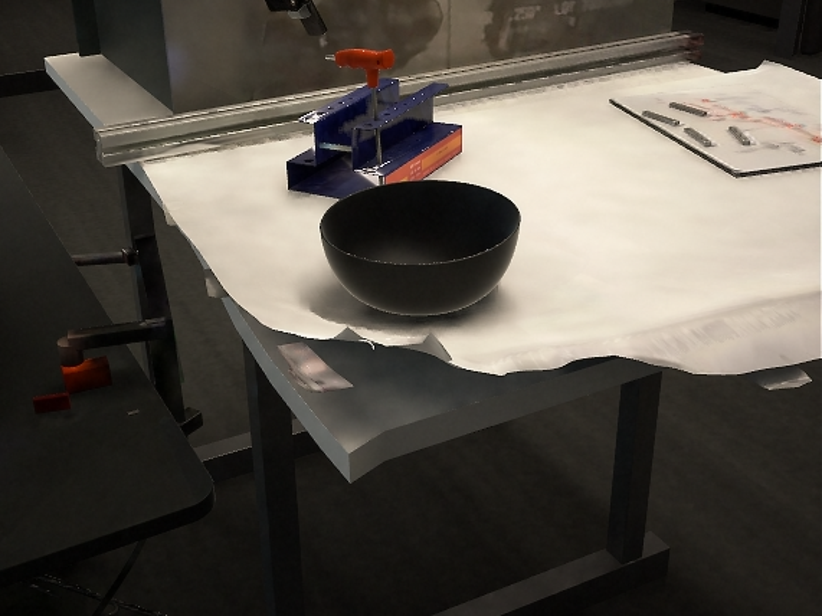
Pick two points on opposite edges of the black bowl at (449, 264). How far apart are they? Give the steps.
Real size ≈ 15.6 cm
Edges: (323, 247), (515, 247)
Size in pixels = 515 - 323 = 192 px
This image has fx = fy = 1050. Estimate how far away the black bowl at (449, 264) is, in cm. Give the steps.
Depth = focal length × real size / size in pixels = 1050 × 15.6 / 192 = 85.3 cm
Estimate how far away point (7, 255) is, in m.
1.061
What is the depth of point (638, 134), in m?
1.277
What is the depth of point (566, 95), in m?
1.441
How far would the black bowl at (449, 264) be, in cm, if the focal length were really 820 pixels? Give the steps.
Depth = focal length × real size / size in pixels = 820 × 15.6 / 192 = 66.6 cm
